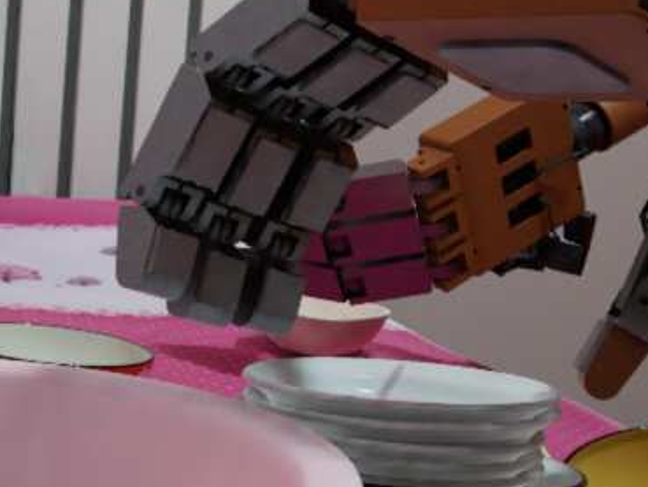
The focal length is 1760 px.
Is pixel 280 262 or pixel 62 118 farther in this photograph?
pixel 62 118

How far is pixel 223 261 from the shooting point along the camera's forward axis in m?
0.774

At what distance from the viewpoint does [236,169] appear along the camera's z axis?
0.765m

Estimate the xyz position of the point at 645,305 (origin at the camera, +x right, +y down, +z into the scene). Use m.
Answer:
(0.132, 0.025, 0.727)

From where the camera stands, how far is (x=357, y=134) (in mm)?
811

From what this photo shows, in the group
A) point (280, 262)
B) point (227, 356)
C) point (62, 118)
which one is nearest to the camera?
point (280, 262)

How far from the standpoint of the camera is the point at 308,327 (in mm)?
1441

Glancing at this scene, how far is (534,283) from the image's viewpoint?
105.98 inches

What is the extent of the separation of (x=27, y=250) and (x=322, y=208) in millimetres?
1122

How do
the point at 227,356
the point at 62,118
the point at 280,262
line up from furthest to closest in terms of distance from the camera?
the point at 62,118 → the point at 227,356 → the point at 280,262

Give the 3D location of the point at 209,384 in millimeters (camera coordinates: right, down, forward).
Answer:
(-87, 107, 1342)

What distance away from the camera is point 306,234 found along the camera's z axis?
0.819 meters

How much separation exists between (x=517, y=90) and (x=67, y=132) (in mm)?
1646

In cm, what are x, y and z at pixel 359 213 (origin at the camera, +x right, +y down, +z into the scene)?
(2.6, -2.2, 132.0)

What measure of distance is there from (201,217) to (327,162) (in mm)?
65

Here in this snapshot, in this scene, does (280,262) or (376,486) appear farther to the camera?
(280,262)

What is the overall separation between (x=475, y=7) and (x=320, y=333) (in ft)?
2.647

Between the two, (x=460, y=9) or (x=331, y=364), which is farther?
(x=331, y=364)

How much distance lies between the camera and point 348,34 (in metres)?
0.734

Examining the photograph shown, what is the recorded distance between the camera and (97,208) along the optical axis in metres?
2.175

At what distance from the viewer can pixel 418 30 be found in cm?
68.4

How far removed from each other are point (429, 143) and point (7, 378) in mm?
630

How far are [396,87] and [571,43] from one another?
0.127 meters
